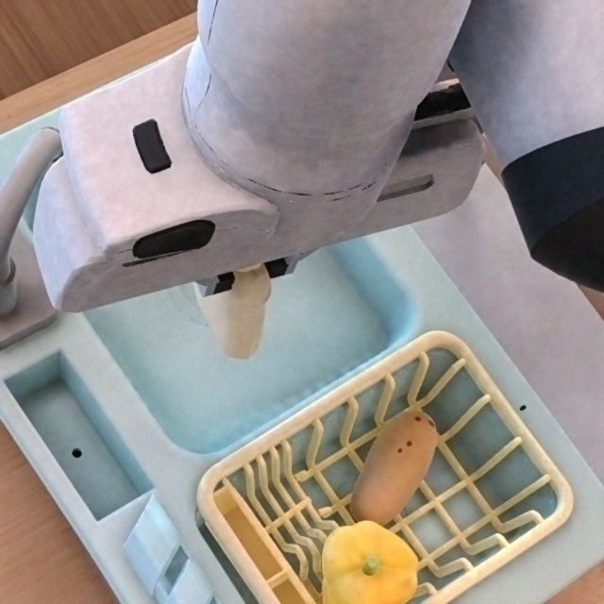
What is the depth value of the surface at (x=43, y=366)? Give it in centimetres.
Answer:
Around 72.2cm
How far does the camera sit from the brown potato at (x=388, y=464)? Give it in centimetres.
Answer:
Around 74.1cm
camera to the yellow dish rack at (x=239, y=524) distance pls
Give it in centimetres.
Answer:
Around 73.0cm
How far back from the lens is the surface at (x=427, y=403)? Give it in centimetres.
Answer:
Around 79.8cm
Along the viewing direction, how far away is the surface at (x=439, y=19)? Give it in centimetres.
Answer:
Around 39.5cm
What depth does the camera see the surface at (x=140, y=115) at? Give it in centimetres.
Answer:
Around 49.4cm
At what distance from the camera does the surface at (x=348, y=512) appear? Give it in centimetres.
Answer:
Around 76.5cm
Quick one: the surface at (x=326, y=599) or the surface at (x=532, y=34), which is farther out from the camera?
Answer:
The surface at (x=326, y=599)
